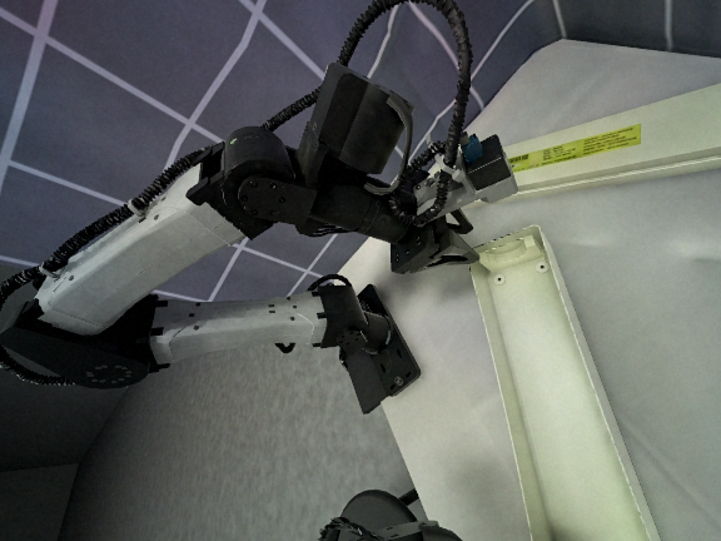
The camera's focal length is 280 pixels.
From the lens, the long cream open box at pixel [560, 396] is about 307 mm away.
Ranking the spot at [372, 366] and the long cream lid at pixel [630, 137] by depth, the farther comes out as the spot at [372, 366].
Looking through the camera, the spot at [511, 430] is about 281 mm away.
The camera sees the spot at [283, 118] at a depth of 252 mm.
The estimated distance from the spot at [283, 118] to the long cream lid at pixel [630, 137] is 371 mm.
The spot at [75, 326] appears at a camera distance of 249 mm.
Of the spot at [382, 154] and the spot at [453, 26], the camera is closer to the spot at [453, 26].
